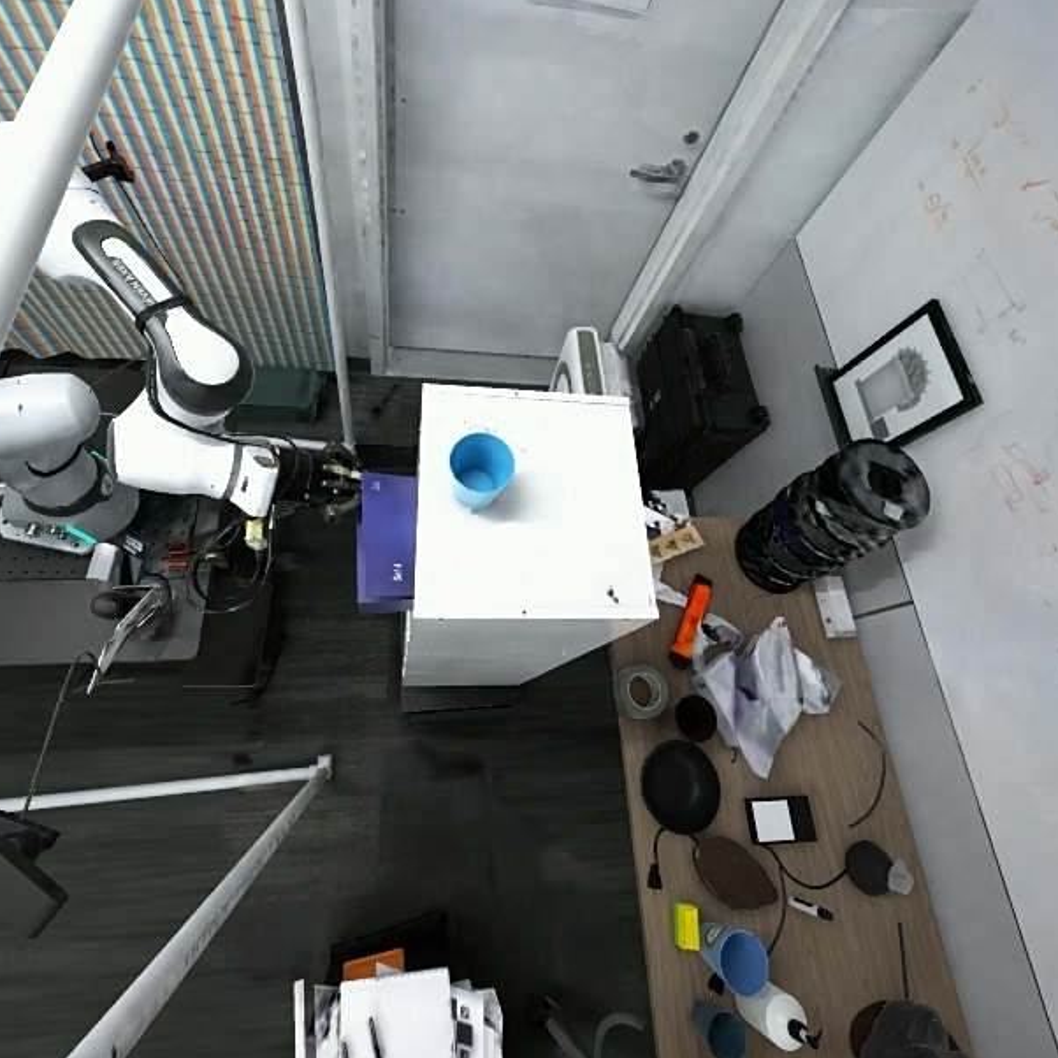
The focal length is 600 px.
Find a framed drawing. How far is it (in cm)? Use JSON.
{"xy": [905, 371], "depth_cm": 136.1}
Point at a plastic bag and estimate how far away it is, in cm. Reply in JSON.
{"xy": [760, 709], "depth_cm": 129.4}
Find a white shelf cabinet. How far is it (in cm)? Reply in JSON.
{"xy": [487, 573], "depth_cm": 71.8}
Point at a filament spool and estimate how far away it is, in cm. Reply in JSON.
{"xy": [846, 550], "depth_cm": 127.5}
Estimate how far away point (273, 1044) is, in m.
1.519
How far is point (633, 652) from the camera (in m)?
1.385
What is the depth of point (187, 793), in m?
1.718
